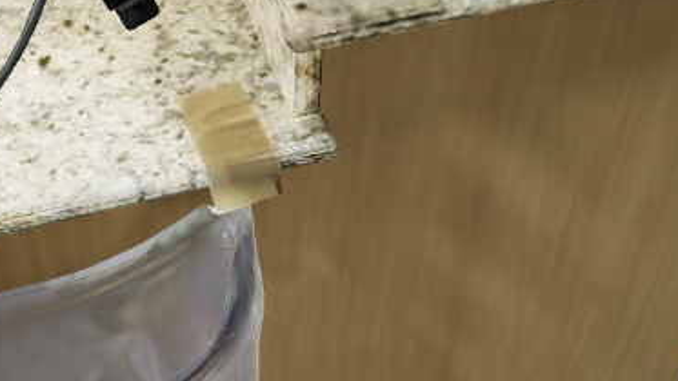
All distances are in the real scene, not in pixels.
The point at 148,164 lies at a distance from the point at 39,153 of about 76 millimetres.
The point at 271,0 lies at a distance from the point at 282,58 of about 75 millimetres.
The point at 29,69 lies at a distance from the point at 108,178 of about 120 millimetres.
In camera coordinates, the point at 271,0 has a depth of 937 millimetres.
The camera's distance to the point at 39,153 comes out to 985 millimetres.
